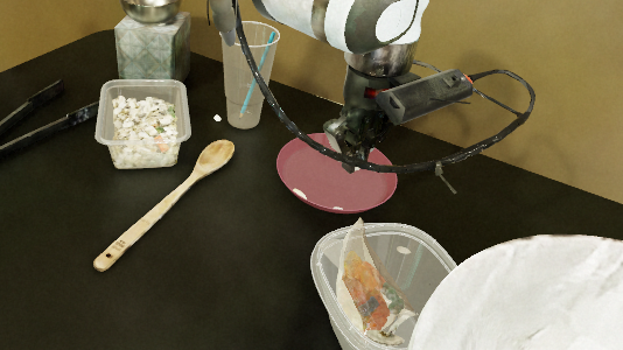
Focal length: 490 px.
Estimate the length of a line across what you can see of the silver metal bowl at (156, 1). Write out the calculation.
Actual size: about 11.4 cm
Opposite edges: (119, 1), (183, 1)
Size in pixels = 183 - 119 = 64 px
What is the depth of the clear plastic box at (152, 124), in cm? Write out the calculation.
Actual size: about 13.9 cm
Opposite edges: (97, 124), (190, 124)
Size in pixels = 190 - 97 = 93 px
Depth = focal length * actual size / size in pixels = 490 * 13.9 / 93 = 73.2 cm
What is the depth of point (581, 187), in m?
0.800
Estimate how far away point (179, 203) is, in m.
0.712
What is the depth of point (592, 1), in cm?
68.1
